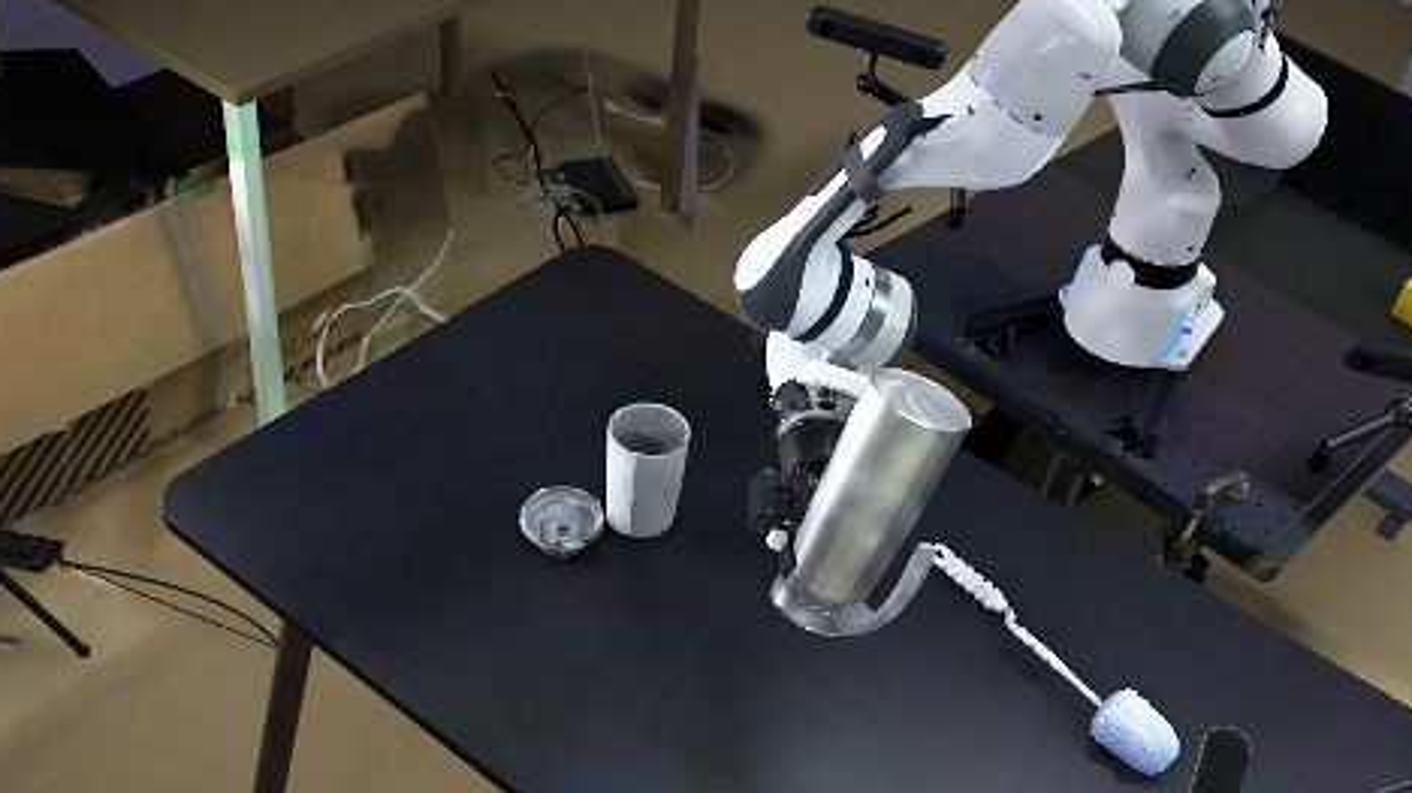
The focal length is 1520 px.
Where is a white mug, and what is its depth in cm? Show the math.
Pixel: (644, 429)
Edges: (648, 404), (648, 535)
Size in pixels = 535 − 404 = 131 px
Real size ≈ 14.0 cm
Depth = focal length × real size ÷ size in pixels = 1520 × 14.0 ÷ 131 = 162.4 cm
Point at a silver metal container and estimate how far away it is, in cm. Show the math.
Pixel: (915, 417)
Edges: (823, 635), (939, 386)
Size in pixels = √((939 − 823)² + (635 − 386)²) = 275 px
Real size ≈ 24.5 cm
Depth = focal length × real size ÷ size in pixels = 1520 × 24.5 ÷ 275 = 135.4 cm
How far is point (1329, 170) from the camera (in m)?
2.24
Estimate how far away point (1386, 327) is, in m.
2.06
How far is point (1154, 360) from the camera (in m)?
1.82
